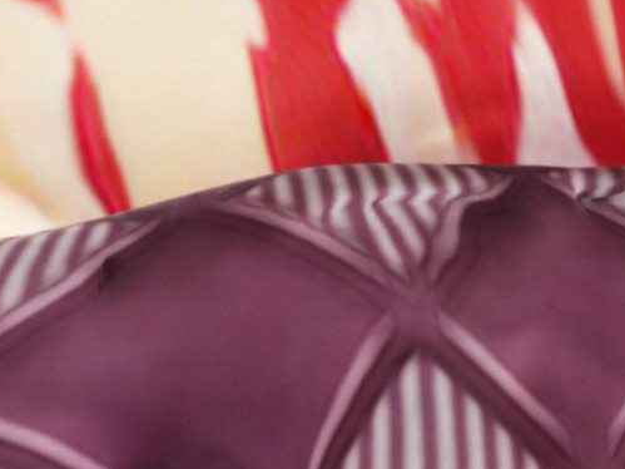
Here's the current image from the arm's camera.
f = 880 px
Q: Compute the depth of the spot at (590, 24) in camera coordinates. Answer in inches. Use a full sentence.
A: The range from the camera to the spot at (590, 24) is 13.1 inches.
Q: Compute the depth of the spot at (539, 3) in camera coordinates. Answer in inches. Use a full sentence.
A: The range from the camera to the spot at (539, 3) is 13.0 inches.
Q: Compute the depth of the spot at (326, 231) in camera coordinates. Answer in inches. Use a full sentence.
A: The range from the camera to the spot at (326, 231) is 7.0 inches.
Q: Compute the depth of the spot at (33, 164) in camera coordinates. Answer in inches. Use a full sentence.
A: The range from the camera to the spot at (33, 164) is 13.6 inches.
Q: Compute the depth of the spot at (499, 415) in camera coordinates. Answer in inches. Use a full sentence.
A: The range from the camera to the spot at (499, 415) is 6.2 inches.
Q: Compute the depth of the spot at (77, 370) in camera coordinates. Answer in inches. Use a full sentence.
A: The range from the camera to the spot at (77, 370) is 6.4 inches.
